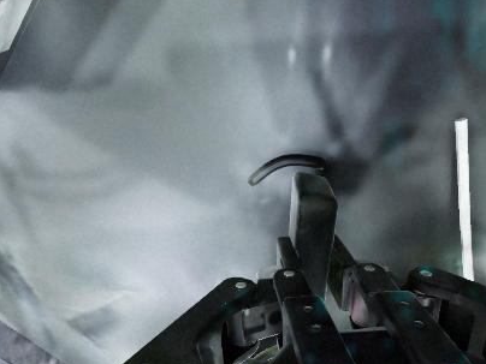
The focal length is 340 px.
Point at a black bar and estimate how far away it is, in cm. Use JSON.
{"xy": [310, 236], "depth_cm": 14.6}
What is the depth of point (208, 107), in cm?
14.9
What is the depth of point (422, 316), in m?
0.093
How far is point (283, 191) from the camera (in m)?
0.176
